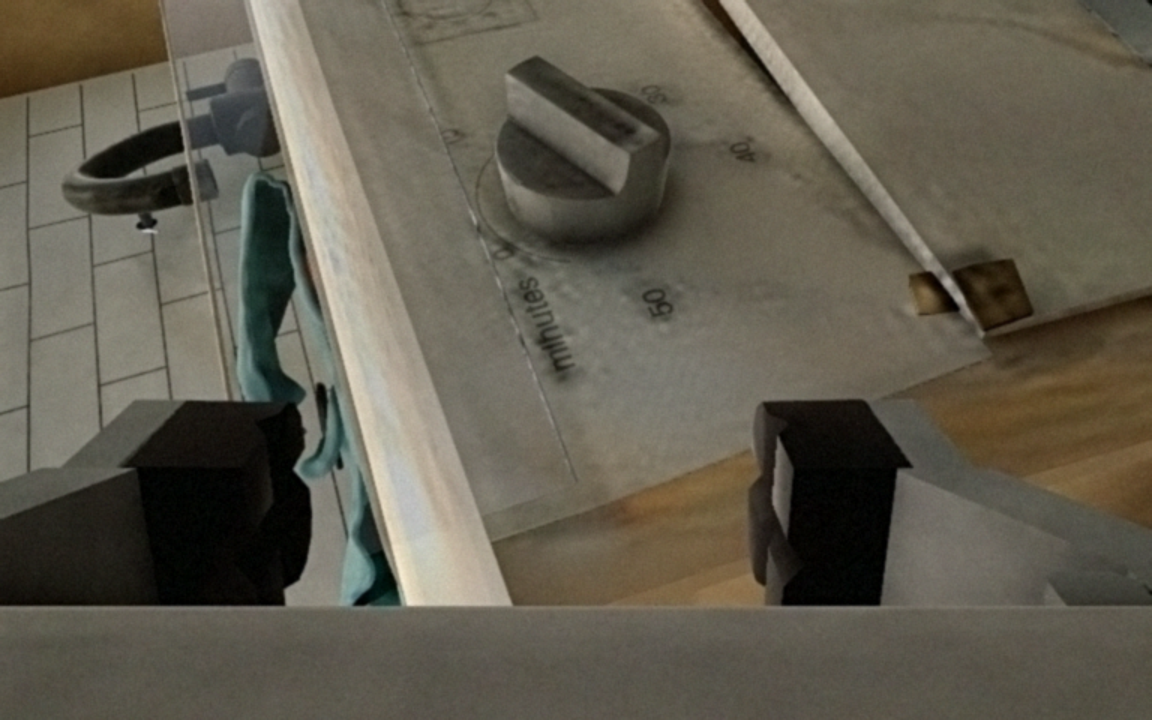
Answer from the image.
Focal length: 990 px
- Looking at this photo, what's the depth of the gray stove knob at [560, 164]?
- 8.5 inches
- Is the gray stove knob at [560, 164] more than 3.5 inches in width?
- nope
